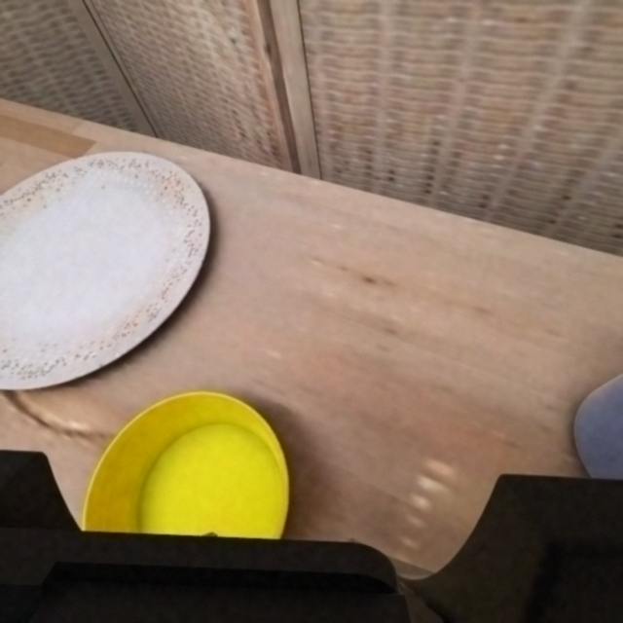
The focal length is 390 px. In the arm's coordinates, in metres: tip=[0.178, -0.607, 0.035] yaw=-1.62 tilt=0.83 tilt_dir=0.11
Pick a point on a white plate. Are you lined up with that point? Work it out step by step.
White plate: at (99, 230)
Spot straight below the gripper: (315, 537)
Gap right in the image ≈ -0.215 m
Gap up in the image ≈ 0.248 m
Image right, in the arm's axes = (cos(yaw), sin(yaw)) = (cos(-1.62), sin(-1.62)) = (-0.049, -0.999)
Image up, in the arm's axes = (-sin(yaw), cos(yaw)) = (0.999, -0.049)
Move = gap right × image right + gap up × image up = -0.215 × (-0.049, -0.999) + 0.248 × (0.999, -0.049) = (0.258, 0.203) m
Goal = tip + move = (0.178, -0.607) + (0.258, 0.203) = (0.436, -0.404) m
Distance to move = √(0.258² + 0.203²) = 0.328 m
Lined up (within 0.02 m)? 0.328 ≥ 0.02, so no
